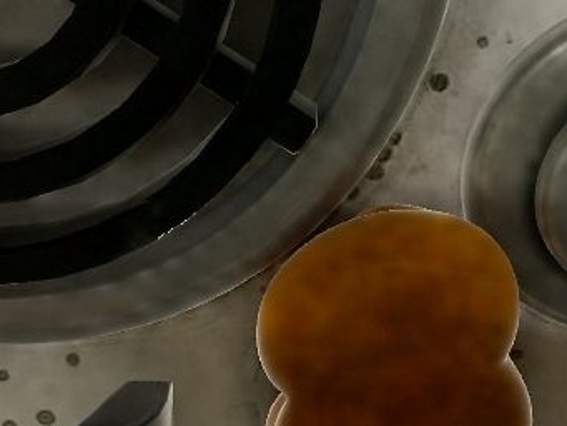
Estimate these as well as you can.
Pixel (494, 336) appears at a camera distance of 4 inches.
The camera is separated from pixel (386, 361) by 4 inches.
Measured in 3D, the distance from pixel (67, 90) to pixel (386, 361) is 2 inches.
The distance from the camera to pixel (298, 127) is 4 inches.
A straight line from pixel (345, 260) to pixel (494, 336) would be 1 inch long.
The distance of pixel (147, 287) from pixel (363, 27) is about 2 inches.
